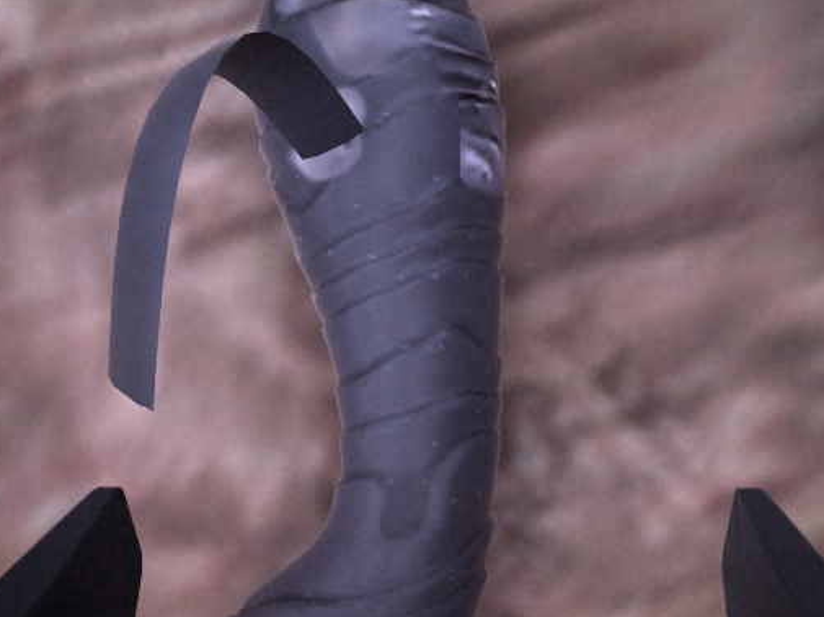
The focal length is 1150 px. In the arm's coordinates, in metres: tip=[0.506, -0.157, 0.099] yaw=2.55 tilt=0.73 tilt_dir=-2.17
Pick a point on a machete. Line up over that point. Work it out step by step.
Machete: at (410, 196)
Where the gripper would land: (442, 472)
Gap right in the image ≈ -0.005 m
Gap up in the image ≈ 0.046 m
Image right, in the arm's axes = (cos(yaw), sin(yaw)) = (cos(2.55), sin(2.55)) = (-0.830, 0.558)
Image up, in the arm's axes = (-sin(yaw), cos(yaw)) = (-0.558, -0.830)
Move = gap right · image right + gap up · image up = -0.005 · (-0.830, 0.558) + 0.046 · (-0.558, -0.830) = (-0.022, -0.041) m
Target = tip + move = (0.506, -0.157) + (-0.022, -0.041) = (0.484, -0.198) m
Length of the move = √((-0.022)² + (-0.041)²) = 0.047 m
Lined up to begin with (within 0.02 m)? 0.047 ≥ 0.02, so no
